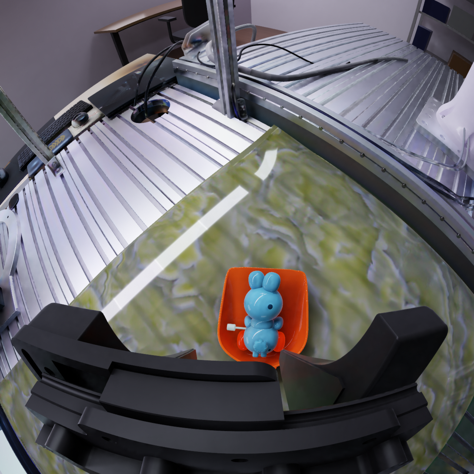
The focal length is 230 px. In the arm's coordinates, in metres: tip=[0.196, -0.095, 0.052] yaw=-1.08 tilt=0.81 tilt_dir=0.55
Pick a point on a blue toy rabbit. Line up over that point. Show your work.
Blue toy rabbit: pixel (263, 292)
Going straight down, the gripper lands at: (243, 348)
Error right in the picture ≈ 0.021 m
Error up in the picture ≈ 0.056 m
Picture right, in the arm's axes = (cos(yaw), sin(yaw)) = (cos(-1.08), sin(-1.08)) = (0.471, -0.882)
Picture up, in the arm's axes = (-sin(yaw), cos(yaw)) = (0.882, 0.471)
Move = error right × picture right + error up × picture up = 0.021 × (0.471, -0.882) + 0.056 × (0.882, 0.471) = (0.059, 0.008) m
Goal = tip + move = (0.196, -0.095) + (0.059, 0.008) = (0.255, -0.087) m
Length of the move = √(0.059² + 0.008²) = 0.060 m
Lined up before the move (within 0.02 m)? 0.060 ≥ 0.02, so no
